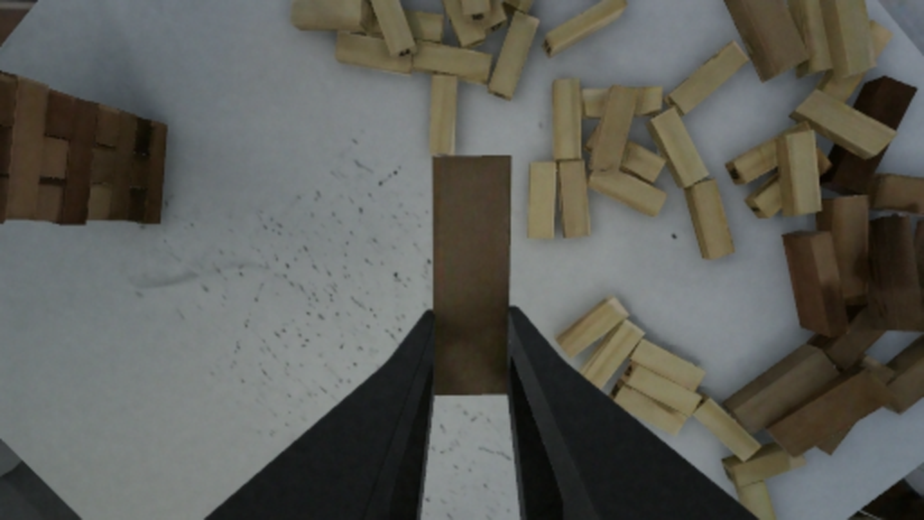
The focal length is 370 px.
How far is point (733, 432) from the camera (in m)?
0.259
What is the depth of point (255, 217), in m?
0.267
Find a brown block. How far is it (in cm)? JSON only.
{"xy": [471, 352], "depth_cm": 10.9}
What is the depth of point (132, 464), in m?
0.290
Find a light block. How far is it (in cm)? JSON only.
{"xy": [704, 412], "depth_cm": 25.8}
